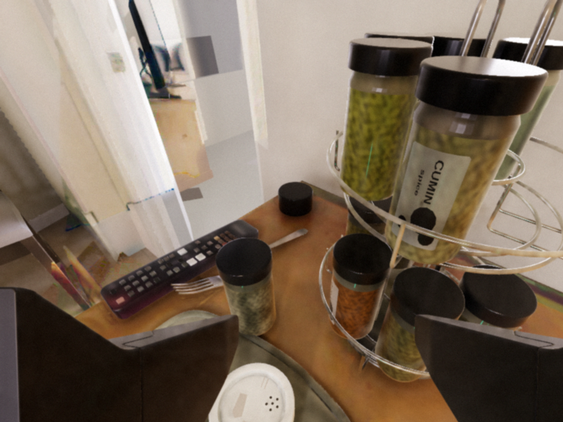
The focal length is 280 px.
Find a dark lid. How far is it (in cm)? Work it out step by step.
Pixel: (299, 194)
Endpoints: (278, 199), (313, 199)
Apparent size = 313 - 278 = 35 px
Real size ~ 5.1 cm
Depth = focal length * real size / apparent size = 280 * 5.1 / 35 = 40.8 cm
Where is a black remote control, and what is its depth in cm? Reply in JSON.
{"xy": [135, 285], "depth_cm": 28.6}
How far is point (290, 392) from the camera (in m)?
0.143
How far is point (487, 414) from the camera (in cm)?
6.5
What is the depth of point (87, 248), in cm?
159.1
